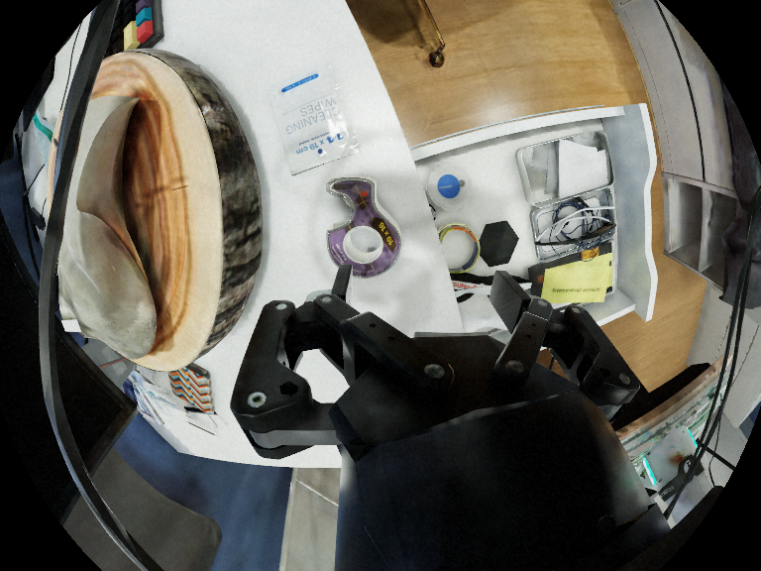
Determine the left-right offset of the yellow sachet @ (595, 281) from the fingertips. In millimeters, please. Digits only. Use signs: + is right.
315

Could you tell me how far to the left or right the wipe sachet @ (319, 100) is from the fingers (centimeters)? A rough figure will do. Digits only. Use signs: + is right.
-7

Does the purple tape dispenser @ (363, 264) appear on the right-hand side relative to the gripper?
No

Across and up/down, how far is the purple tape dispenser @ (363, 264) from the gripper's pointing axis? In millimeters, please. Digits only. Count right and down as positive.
[-39, 10]

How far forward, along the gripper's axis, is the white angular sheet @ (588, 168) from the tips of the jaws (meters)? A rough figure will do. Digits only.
0.17

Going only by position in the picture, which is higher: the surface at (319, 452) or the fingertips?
The fingertips

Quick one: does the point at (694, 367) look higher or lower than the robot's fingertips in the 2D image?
Lower

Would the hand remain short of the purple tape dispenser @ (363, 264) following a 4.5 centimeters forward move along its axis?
No

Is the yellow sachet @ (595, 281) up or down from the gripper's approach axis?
down

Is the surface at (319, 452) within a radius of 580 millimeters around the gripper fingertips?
Yes

